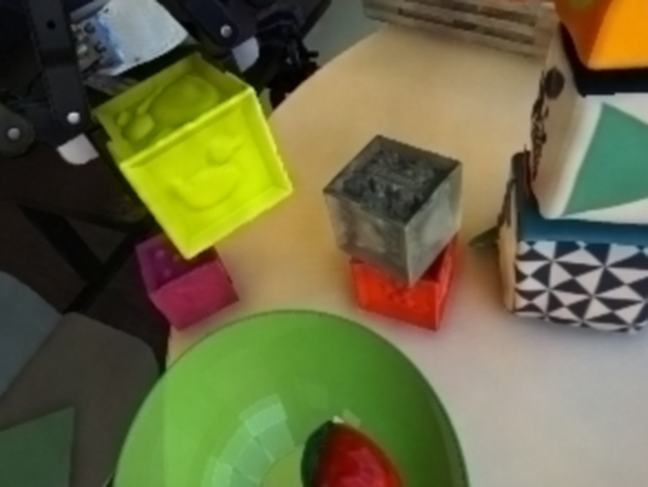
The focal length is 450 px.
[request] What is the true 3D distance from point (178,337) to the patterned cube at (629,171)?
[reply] 295 millimetres
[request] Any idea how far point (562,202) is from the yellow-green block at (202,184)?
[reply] 177 millimetres
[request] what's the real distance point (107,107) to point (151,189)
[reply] 51 millimetres
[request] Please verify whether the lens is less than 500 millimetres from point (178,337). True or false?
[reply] true
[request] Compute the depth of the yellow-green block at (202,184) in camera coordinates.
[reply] 166 millimetres
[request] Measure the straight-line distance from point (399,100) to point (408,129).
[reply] 50 millimetres
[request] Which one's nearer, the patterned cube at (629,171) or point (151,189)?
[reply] point (151,189)
